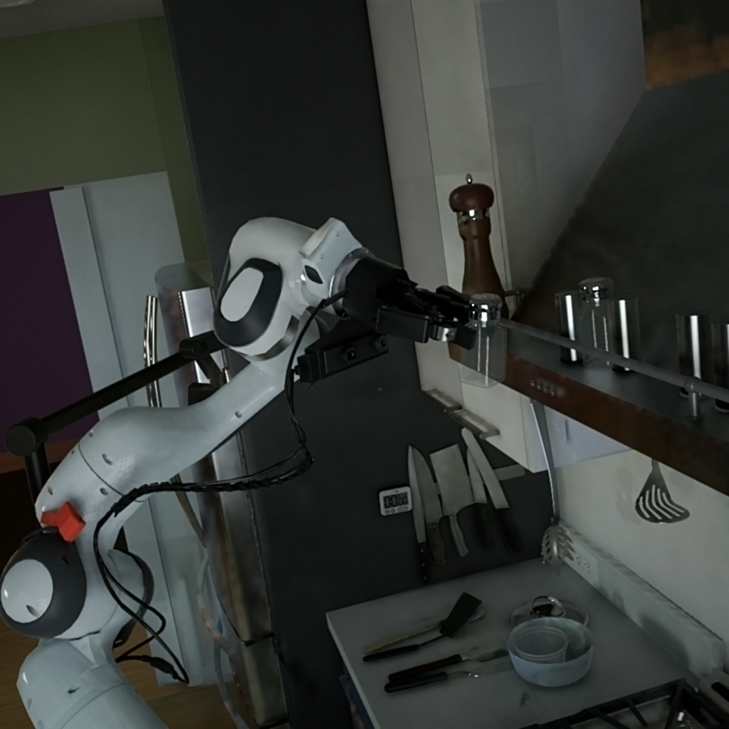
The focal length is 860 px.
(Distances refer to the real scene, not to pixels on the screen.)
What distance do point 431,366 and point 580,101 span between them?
0.75 m

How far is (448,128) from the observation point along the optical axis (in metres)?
1.58

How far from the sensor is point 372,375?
6.805 ft

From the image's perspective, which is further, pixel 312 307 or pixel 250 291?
pixel 312 307

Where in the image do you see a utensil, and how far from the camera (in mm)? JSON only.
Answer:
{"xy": [536, 406], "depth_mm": 1423}

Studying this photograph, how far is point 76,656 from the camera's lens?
99.5cm

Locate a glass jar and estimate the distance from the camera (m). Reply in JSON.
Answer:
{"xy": [486, 359], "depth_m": 0.907}

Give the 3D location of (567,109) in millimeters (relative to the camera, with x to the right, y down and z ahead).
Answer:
(331, -417, 1406)

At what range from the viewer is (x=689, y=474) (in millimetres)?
754

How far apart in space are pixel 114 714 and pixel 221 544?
3.885 feet

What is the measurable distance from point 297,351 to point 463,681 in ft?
3.38

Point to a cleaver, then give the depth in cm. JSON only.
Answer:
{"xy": [446, 478], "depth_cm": 215.2}

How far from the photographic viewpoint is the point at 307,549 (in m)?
2.12

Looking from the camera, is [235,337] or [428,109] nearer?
[235,337]

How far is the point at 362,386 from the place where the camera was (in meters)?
2.07

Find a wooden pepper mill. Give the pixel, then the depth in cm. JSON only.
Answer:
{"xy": [476, 260], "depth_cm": 128.8}

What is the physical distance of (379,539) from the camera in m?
2.16

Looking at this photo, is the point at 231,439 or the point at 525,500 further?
the point at 525,500

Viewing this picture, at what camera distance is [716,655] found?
1.62m

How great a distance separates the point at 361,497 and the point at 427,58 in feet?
3.43

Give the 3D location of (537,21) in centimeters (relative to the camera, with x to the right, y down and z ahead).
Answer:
(27.6, -54.6, 136.8)
